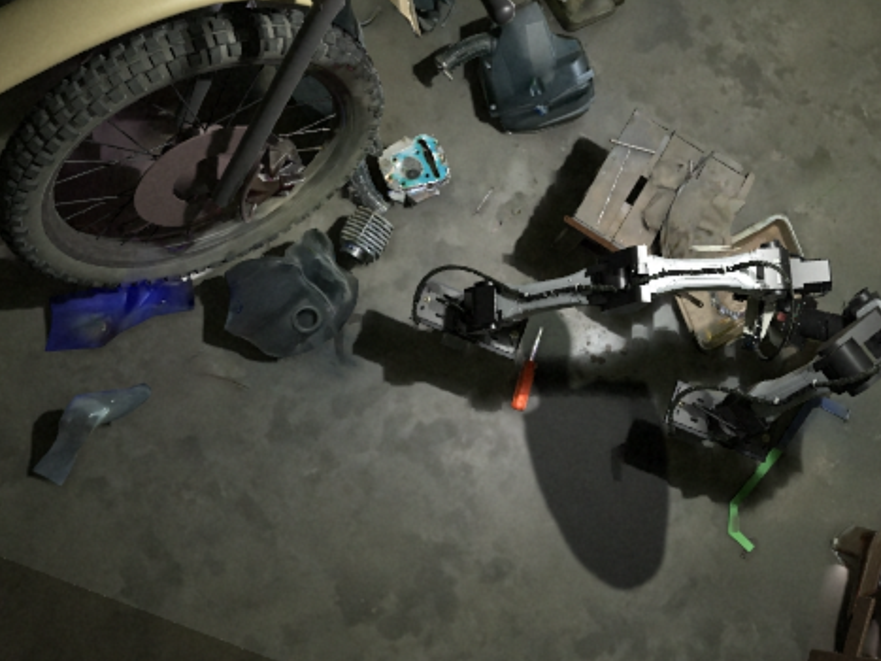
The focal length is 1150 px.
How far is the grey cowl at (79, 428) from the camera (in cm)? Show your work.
Actual size ~ 23.4 cm
Opposite edges: (36, 472), (119, 389)
Size in pixels = sqrt((119 - 36)**2 + (472 - 389)**2) = 117 px
Distance from the camera = focal length * actual size / size in pixels = 1150 * 23.4 / 117 = 230.0 cm
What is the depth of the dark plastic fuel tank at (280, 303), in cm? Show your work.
Actual size ~ 27.3 cm
Opposite edges: (224, 330), (348, 272)
Size in pixels = sqrt((348 - 224)**2 + (330 - 272)**2) = 137 px
Distance from the camera = focal length * actual size / size in pixels = 1150 * 27.3 / 137 = 229.2 cm
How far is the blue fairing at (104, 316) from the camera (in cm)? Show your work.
Actual size ~ 27.3 cm
Opposite edges: (51, 324), (194, 303)
Size in pixels = sqrt((194 - 51)**2 + (324 - 303)**2) = 145 px
Distance from the camera = focal length * actual size / size in pixels = 1150 * 27.3 / 145 = 216.5 cm
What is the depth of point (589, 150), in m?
2.537
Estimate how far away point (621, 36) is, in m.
2.610
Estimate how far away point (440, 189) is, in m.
2.460
